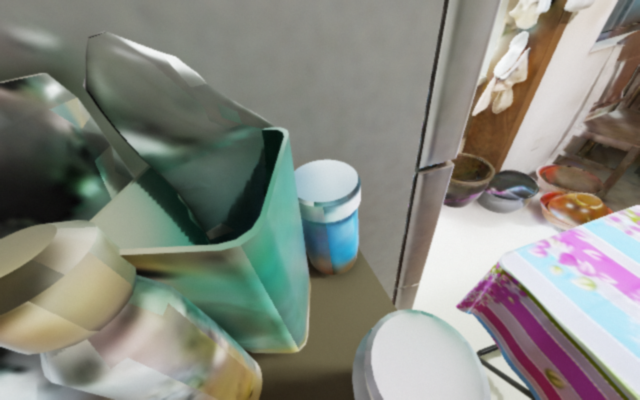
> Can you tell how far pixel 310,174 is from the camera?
188 mm
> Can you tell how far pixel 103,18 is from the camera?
159 mm
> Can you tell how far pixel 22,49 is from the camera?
157 mm
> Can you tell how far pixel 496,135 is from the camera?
1560 mm
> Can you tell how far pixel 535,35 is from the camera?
1202 mm
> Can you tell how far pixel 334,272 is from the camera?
220 mm
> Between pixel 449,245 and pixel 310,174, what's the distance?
1595 mm
